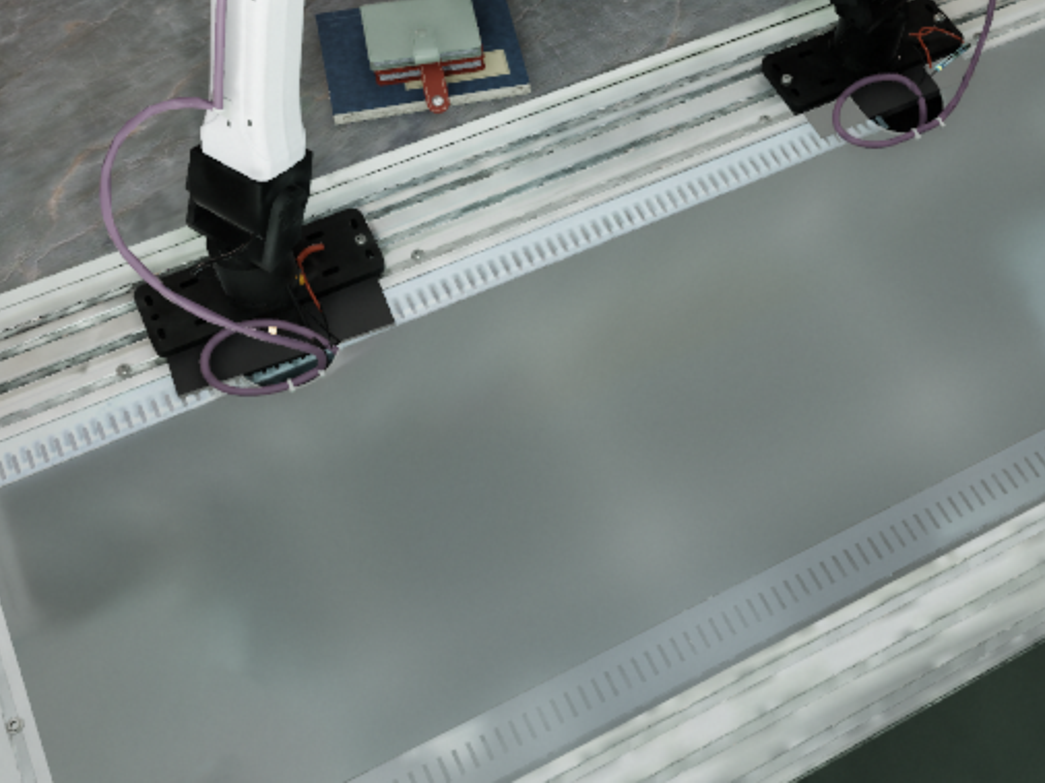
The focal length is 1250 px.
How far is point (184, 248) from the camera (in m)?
1.097
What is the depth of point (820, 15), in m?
1.278
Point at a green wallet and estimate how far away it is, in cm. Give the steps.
Pixel: (391, 46)
Endpoints: (365, 38), (476, 23)
Size in pixels = √((476 - 365)² + (38 - 23)²) = 112 px
Actual size ≈ 10.3 cm
Depth = focal length · actual size / size in pixels = 1250 · 10.3 / 112 = 115.0 cm
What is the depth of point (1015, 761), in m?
1.660
